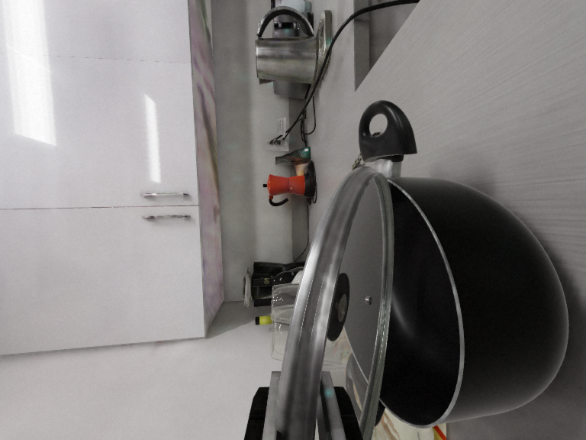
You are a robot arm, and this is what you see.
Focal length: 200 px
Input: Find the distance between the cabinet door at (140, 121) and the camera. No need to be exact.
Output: 0.73 m.
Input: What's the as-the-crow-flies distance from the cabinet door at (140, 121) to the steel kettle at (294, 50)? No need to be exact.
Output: 0.61 m.
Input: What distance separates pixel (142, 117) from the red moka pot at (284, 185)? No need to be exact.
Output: 0.59 m.
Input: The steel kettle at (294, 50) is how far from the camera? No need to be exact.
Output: 0.71 m.
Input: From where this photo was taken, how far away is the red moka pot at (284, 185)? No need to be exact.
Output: 0.94 m.
